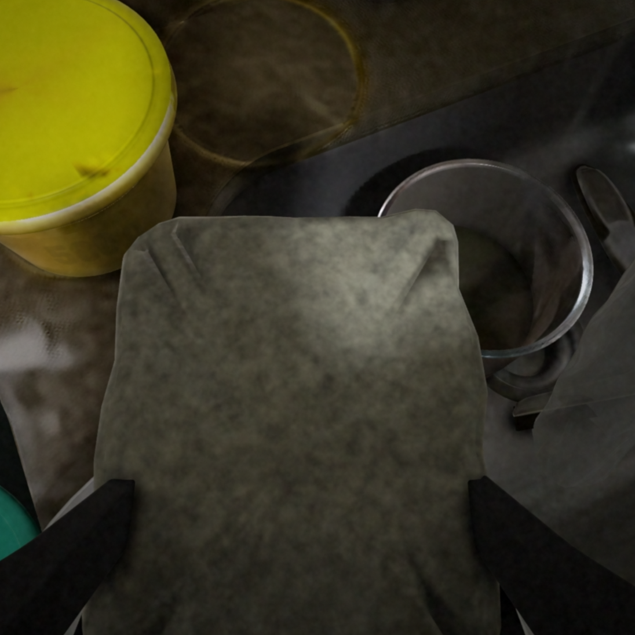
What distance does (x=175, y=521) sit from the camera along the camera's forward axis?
9.2 cm

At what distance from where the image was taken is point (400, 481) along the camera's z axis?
0.094 metres

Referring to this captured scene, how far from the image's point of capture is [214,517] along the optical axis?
9.2 cm

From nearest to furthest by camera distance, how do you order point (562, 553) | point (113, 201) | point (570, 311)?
1. point (562, 553)
2. point (113, 201)
3. point (570, 311)

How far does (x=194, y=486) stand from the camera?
0.094 meters

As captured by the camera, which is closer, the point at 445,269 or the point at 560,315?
the point at 445,269

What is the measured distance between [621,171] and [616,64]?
107 mm

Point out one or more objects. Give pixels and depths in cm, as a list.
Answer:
- squeegee (616, 244): 40.6 cm

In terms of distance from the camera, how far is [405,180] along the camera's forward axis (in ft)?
1.070

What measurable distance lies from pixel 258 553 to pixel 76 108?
0.612 ft

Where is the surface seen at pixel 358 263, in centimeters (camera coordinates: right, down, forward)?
(0.8, -1.1, 10.7)

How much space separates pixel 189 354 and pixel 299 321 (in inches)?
0.83

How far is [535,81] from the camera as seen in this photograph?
0.356m

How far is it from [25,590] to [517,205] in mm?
346

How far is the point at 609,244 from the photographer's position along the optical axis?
1.336 ft

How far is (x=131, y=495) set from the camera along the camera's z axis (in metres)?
0.092

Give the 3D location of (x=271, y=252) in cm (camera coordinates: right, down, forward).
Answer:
(-0.9, -1.3, 10.8)

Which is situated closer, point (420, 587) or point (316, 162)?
point (420, 587)
